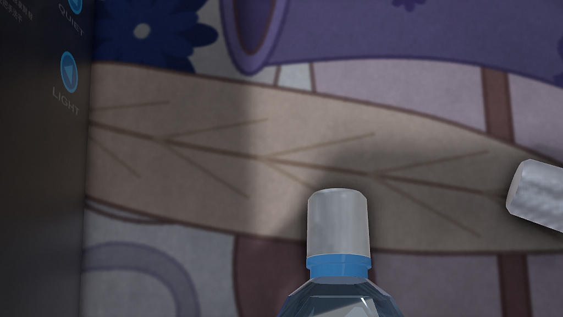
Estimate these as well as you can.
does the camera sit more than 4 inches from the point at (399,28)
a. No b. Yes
b.
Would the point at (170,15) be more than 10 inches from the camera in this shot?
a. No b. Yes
a.
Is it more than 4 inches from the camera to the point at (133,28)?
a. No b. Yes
b.
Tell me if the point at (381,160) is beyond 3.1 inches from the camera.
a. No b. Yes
b.
